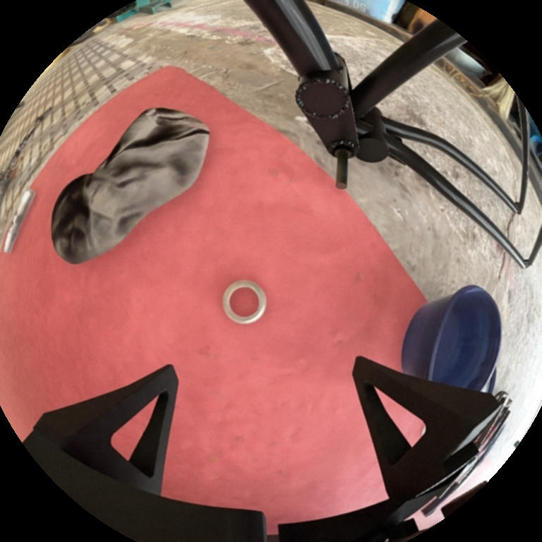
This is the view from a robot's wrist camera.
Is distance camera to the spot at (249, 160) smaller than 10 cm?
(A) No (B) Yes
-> (A)
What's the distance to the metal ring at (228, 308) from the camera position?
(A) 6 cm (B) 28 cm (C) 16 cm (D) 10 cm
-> (C)
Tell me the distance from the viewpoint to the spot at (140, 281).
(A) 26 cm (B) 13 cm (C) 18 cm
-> (C)
